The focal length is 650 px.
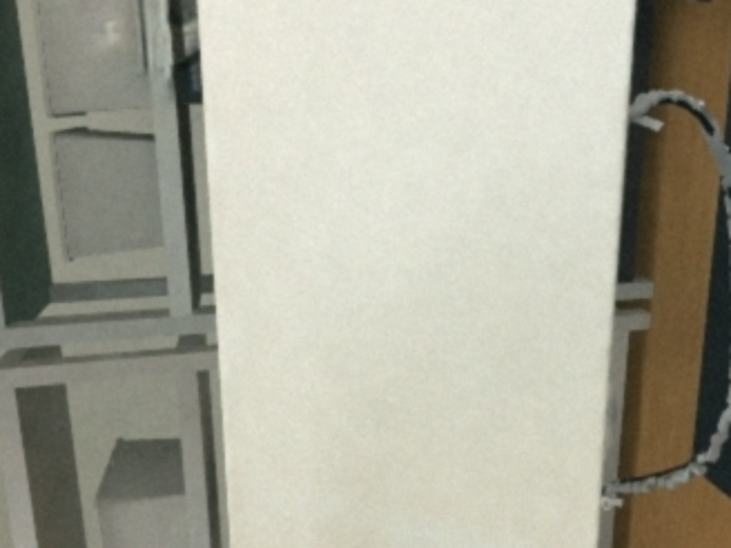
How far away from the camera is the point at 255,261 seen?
98 millimetres

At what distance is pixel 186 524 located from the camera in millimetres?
1870

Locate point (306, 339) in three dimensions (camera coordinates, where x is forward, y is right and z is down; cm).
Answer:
(10.0, -0.9, 1.0)

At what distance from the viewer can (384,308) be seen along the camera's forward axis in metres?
0.098

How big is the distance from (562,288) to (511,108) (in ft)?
0.091

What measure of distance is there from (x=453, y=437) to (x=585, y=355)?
2.4 centimetres

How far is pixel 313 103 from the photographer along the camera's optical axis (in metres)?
0.092

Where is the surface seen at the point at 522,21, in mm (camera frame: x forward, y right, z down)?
(87, 22, -35)

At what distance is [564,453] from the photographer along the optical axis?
102 millimetres

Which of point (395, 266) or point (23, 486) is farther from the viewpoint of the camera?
point (23, 486)

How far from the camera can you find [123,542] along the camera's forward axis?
183.6 cm

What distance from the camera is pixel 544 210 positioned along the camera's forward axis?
0.093 metres

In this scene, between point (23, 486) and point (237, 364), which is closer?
point (237, 364)

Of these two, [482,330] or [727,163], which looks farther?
[727,163]

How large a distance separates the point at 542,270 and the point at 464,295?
1.2 cm

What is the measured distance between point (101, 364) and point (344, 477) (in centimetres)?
170.8

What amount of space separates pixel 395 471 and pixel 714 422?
24.49 inches

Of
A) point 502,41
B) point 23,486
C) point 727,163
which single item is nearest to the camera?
point 502,41

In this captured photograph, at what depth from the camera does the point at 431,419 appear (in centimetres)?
10.2

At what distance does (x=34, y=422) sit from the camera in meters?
1.792

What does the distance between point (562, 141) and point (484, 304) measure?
26 millimetres

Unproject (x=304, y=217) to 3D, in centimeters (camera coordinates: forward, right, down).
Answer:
(9.6, -0.9, -0.8)

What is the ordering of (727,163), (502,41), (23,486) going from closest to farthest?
(502,41)
(727,163)
(23,486)
